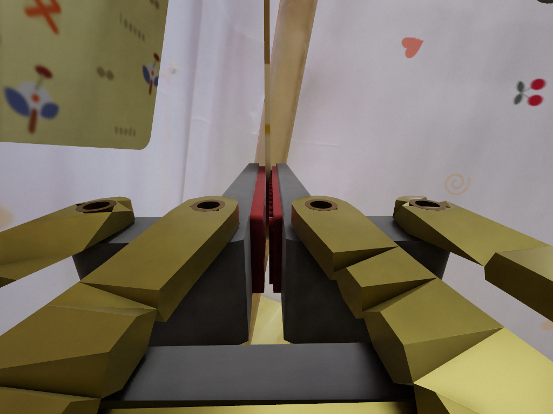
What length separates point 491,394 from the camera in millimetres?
15

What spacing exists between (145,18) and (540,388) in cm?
12.8

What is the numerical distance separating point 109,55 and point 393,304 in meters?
0.10

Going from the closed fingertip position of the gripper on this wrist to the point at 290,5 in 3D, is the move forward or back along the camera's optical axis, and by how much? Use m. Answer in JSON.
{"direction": "forward", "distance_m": 0.087}

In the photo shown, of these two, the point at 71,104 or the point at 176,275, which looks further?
the point at 71,104

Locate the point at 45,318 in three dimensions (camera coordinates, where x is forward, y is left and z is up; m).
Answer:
(0.020, 0.019, -0.009)

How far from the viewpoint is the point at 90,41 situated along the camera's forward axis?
0.240ft

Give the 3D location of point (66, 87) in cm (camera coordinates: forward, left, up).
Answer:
(7.0, 6.0, 3.5)

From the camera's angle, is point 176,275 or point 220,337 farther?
point 220,337

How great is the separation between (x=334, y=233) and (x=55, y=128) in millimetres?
85

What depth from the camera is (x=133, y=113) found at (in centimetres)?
9.7

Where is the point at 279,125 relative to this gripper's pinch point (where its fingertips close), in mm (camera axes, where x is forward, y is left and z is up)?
(108, -6, 65)

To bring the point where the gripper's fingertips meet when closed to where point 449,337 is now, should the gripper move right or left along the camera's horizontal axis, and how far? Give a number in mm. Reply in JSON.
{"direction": "right", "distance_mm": 17}

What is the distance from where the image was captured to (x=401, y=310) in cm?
2.1

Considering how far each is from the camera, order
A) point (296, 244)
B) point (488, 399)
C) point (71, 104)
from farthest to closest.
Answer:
point (71, 104), point (296, 244), point (488, 399)

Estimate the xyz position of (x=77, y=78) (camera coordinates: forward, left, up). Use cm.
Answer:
(7.2, 5.9, 3.8)

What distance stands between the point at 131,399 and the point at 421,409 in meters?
0.02

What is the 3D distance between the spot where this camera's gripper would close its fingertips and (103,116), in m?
0.07

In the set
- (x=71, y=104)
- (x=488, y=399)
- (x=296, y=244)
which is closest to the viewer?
(x=488, y=399)

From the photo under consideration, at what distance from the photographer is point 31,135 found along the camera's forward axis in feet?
0.21

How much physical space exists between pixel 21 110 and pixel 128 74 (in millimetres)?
39

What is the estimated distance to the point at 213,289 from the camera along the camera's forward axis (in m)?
0.04

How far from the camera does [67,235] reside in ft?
0.12

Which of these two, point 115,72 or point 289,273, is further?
point 115,72

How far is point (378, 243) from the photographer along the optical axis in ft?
0.10

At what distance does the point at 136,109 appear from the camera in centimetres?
9.8
